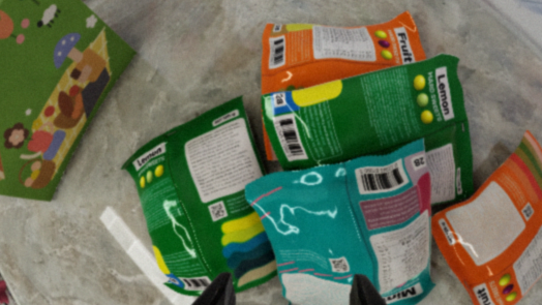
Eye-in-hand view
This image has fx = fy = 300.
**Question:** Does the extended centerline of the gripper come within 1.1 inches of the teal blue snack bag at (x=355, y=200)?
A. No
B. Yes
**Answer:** A

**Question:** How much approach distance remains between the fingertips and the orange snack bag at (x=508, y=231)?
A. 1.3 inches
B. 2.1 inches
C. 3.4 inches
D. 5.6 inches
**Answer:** C

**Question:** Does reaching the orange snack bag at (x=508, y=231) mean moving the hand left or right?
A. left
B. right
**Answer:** B

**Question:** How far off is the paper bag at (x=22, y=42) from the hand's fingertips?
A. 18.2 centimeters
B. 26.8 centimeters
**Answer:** B

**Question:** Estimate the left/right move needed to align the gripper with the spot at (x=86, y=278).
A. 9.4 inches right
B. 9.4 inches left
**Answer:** B

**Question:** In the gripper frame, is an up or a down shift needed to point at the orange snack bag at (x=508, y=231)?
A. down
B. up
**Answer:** A

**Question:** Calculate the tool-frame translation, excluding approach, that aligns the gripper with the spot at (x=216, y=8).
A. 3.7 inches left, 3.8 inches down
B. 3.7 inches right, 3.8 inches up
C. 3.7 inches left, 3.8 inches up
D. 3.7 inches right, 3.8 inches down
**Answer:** C

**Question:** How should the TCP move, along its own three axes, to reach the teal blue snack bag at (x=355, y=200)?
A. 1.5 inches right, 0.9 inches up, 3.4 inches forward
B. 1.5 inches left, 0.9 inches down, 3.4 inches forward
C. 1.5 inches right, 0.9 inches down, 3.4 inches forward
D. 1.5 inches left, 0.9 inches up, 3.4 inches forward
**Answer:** C

